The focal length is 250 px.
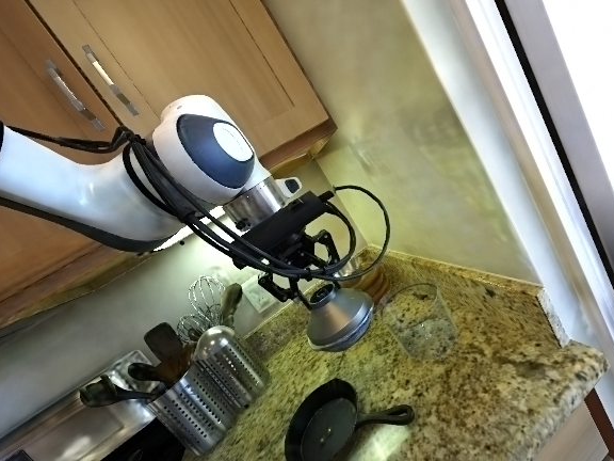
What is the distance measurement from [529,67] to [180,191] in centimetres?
84.4

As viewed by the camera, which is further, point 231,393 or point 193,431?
point 231,393

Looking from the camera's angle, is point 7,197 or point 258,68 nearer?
point 7,197

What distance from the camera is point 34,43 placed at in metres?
0.482

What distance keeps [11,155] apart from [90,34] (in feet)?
1.373

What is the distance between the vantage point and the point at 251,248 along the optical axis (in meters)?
0.235

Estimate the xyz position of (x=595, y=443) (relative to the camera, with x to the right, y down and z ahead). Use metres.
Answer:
(0.419, 0.309, 0.307)

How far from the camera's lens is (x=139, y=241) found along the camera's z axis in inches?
11.67

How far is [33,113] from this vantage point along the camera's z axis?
49.2 cm

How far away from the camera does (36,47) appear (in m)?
0.482

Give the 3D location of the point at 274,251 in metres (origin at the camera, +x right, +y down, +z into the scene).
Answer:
(-0.044, 0.031, 0.383)

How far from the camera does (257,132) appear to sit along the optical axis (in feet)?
1.772

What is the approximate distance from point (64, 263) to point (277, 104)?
1.608 ft

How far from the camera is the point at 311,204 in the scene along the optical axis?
313 mm

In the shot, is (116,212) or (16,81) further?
(16,81)

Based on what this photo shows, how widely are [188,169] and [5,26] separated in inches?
20.31

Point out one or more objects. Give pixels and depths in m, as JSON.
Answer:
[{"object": "black pasta server", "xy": [96, 391], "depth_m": 0.611}, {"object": "silver kitchen utensil", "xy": [209, 340], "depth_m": 0.593}, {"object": "clear food processor bowl", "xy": [418, 302], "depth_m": 0.535}, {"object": "small black frying pan", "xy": [329, 419], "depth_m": 0.474}, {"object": "silver utensil holder", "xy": [180, 417], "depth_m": 0.619}, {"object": "grey cone", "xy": [324, 333], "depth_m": 0.401}]

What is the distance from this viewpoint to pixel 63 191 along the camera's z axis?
0.822 ft
